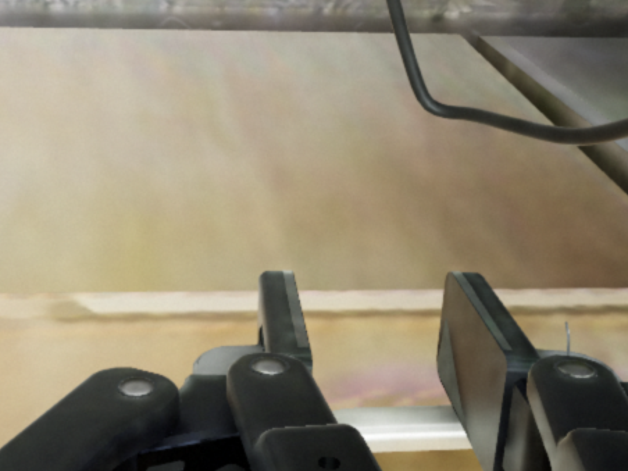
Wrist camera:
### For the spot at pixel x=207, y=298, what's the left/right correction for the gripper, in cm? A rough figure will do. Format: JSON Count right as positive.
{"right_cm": -3}

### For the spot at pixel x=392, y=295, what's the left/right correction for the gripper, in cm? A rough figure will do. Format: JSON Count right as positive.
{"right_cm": 2}

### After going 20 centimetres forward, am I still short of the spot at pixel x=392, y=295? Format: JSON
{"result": false}

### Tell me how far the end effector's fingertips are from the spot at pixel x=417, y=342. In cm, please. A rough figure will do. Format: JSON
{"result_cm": 8}

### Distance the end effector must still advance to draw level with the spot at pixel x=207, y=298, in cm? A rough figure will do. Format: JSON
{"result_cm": 8}

